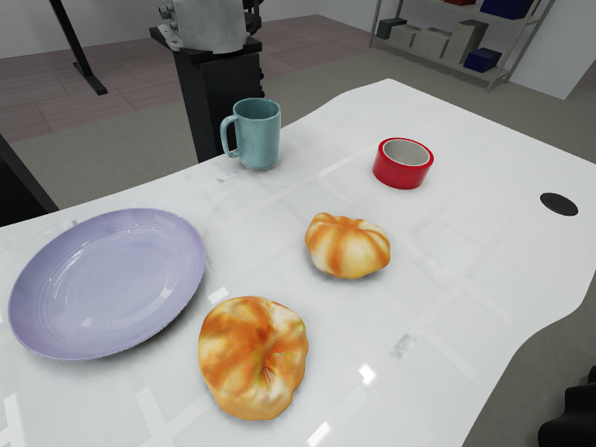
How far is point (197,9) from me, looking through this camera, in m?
It's 0.537 meters away.

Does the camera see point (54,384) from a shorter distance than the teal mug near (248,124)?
yes

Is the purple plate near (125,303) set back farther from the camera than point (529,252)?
no

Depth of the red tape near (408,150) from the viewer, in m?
0.535 meters.

